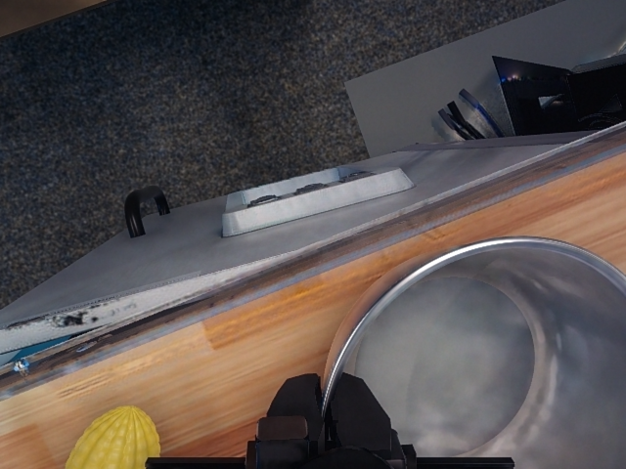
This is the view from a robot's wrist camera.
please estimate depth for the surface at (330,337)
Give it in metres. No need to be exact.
0.22 metres

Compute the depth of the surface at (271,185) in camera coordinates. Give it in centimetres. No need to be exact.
48 centimetres

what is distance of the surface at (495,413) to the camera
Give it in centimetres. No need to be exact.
23 centimetres

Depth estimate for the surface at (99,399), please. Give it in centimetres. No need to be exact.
21 centimetres

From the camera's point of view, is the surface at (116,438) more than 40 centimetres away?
no

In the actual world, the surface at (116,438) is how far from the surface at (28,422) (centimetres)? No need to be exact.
5 centimetres

